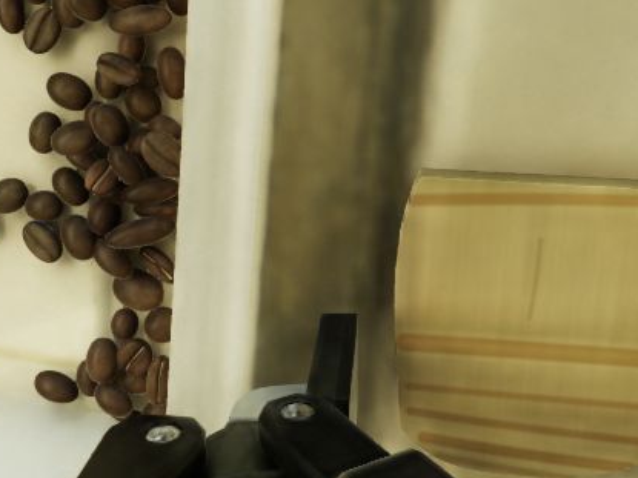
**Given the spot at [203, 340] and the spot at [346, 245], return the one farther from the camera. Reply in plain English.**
For the spot at [203, 340] versus the spot at [346, 245], the deeper object is the spot at [346, 245].

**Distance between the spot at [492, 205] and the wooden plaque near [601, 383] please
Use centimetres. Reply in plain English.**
The distance from the spot at [492, 205] to the wooden plaque near [601, 383] is 4.6 centimetres.

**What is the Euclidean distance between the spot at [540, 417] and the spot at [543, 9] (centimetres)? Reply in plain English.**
The vector from the spot at [540, 417] to the spot at [543, 9] has a length of 8.5 centimetres.

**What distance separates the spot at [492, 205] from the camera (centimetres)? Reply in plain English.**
From the lens, the spot at [492, 205] is about 15.4 centimetres away.

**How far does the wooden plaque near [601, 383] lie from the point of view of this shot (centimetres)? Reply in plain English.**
The wooden plaque near [601, 383] has a depth from the camera of 16.3 centimetres.

